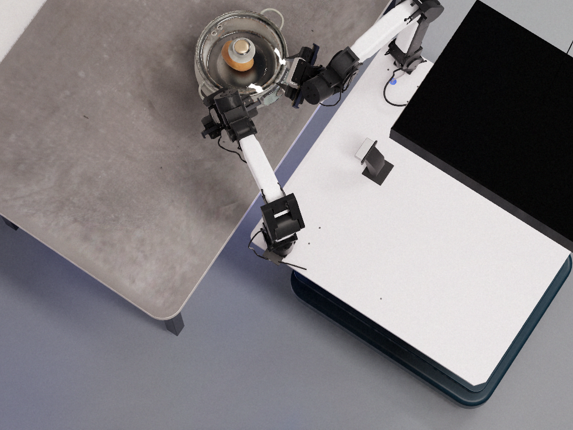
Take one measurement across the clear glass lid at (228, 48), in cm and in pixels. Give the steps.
True span ≈ 23.7 cm
Edge pixels: (197, 40), (285, 65)
Span in pixels = √((285 − 197)² + (65 − 40)²) = 91 px
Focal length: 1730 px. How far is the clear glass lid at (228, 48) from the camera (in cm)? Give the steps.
Depth = focal length × true span / span in pixels = 1730 × 23.7 / 91 = 450.6 cm
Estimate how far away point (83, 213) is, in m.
4.502
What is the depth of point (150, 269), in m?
4.469
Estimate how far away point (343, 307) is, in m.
5.057
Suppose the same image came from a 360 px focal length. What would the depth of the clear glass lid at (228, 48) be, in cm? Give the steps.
Depth = focal length × true span / span in pixels = 360 × 23.7 / 91 = 93.8 cm
